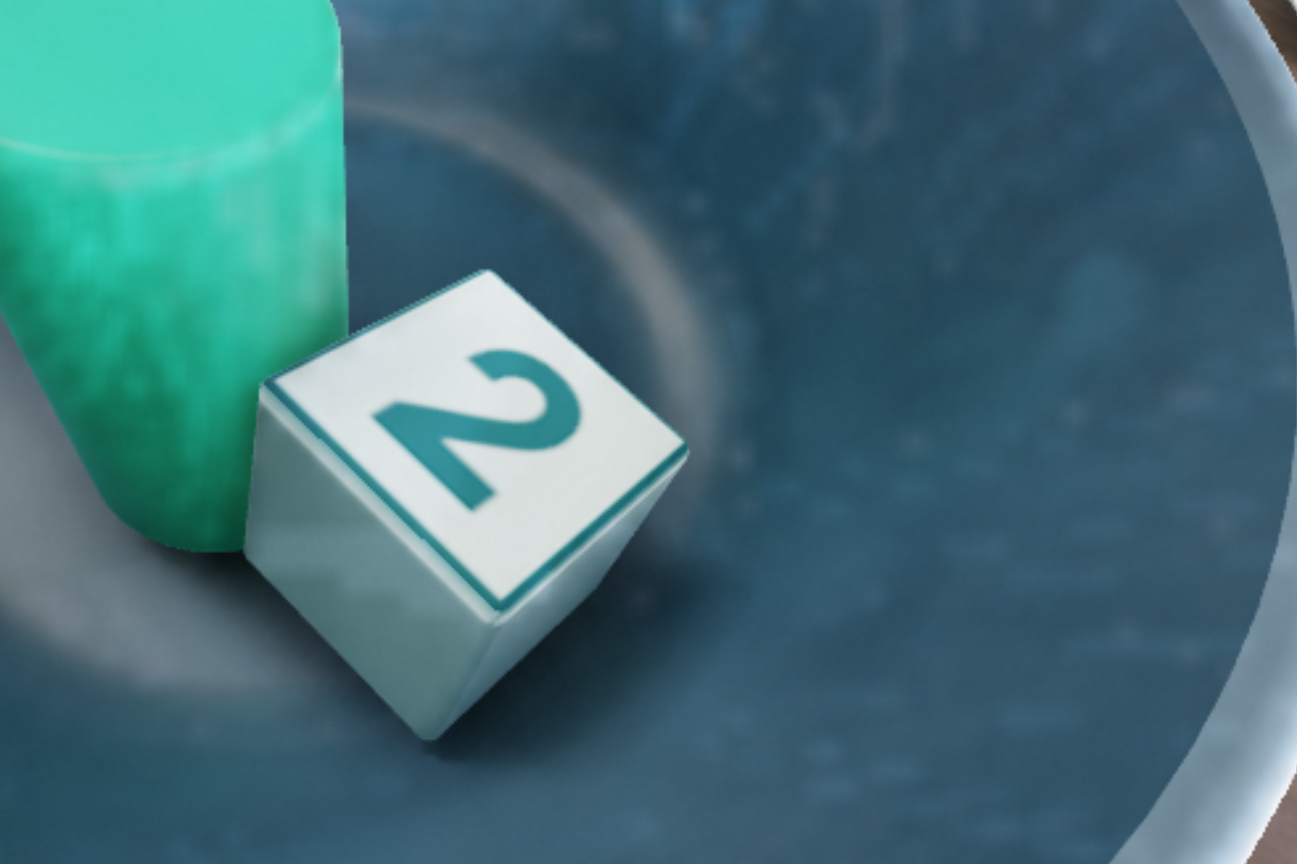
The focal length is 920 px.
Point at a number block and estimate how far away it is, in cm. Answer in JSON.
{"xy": [431, 442], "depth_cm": 8.1}
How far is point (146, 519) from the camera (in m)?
0.10
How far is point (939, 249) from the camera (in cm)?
10.6
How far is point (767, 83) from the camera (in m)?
0.13
